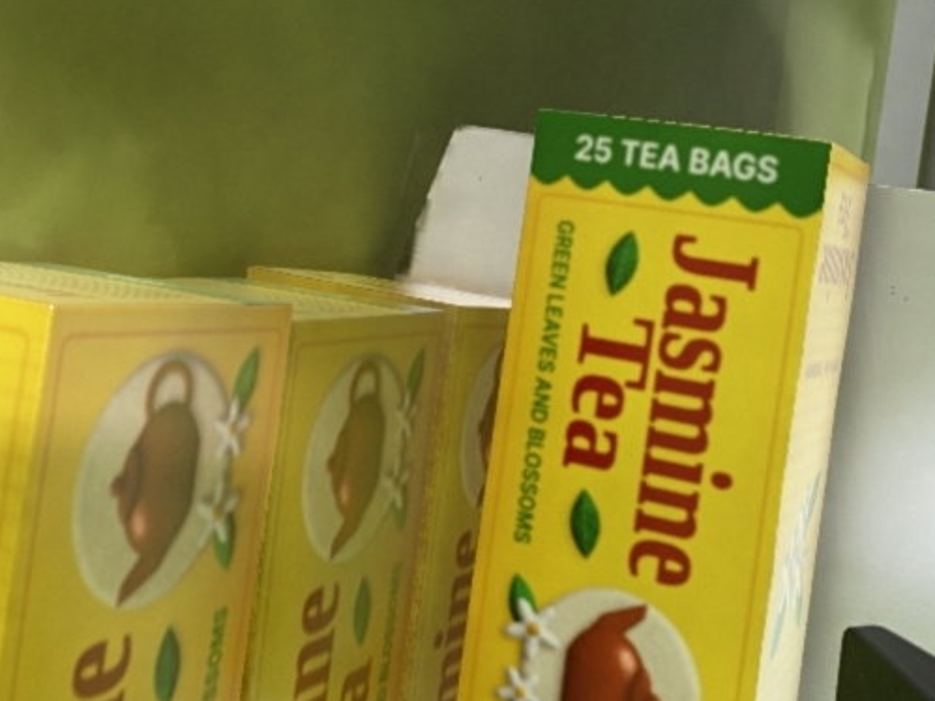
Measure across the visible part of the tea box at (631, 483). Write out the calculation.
True span ≈ 7.2 cm
Opposite edges: (489, 465), (820, 509)
Span in the image = √((820 − 489)² + (509 − 465)²) = 334 px
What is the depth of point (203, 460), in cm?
22.3
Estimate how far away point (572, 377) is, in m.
0.29
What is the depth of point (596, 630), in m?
0.28
